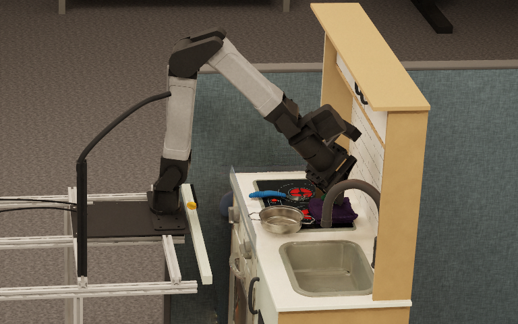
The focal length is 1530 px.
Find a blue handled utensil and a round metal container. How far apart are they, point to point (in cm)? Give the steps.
Blue handled utensil: pixel (255, 195), depth ≈ 353.7 cm
Round metal container: pixel (288, 215), depth ≈ 344.8 cm
Difference in the image plane ≈ 8.5 cm
Depth difference = 353.7 − 344.8 = 8.9 cm
Distance = √(difference in the image plane² + depth difference²) = √(8.5² + 8.9²) = 12.3 cm
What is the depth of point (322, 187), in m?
3.396
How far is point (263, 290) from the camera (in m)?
3.289
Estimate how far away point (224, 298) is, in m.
3.909
